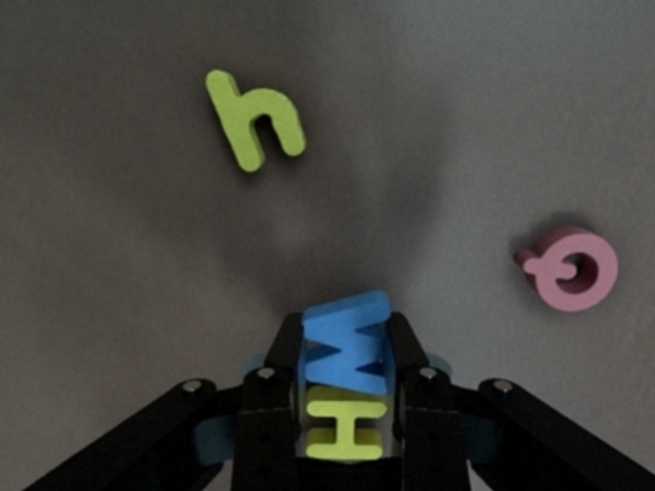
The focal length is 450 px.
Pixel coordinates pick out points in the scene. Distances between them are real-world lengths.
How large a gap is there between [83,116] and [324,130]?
0.084 metres

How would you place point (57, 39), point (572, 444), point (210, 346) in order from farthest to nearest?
point (210, 346) → point (57, 39) → point (572, 444)

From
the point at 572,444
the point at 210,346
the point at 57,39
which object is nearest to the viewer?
the point at 572,444

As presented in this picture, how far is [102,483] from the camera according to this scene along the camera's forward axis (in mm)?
86

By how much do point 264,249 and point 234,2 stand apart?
0.083m

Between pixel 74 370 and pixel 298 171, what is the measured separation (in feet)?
0.419

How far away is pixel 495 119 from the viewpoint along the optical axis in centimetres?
15.9

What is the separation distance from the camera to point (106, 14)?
0.151 meters

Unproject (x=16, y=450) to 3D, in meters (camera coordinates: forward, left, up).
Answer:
(0.203, 0.141, -0.093)

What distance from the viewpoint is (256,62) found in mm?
155

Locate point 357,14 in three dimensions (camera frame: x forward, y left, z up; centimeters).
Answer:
(15.0, -1.0, 7.5)

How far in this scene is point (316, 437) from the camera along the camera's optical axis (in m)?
0.192

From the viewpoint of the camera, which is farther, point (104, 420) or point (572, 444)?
point (104, 420)

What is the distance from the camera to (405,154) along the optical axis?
0.535 feet

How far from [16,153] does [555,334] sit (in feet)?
0.717

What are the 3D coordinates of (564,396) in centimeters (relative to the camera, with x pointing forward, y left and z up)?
(19.3, -10.5, -6.7)

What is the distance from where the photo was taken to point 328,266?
0.176 metres

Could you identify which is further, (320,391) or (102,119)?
(320,391)

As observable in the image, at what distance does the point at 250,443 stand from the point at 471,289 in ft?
0.386

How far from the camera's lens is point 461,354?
18.7cm

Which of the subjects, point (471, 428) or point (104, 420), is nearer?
point (471, 428)

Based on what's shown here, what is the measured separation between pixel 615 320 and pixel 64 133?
0.224 metres

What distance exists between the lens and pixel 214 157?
0.539 ft
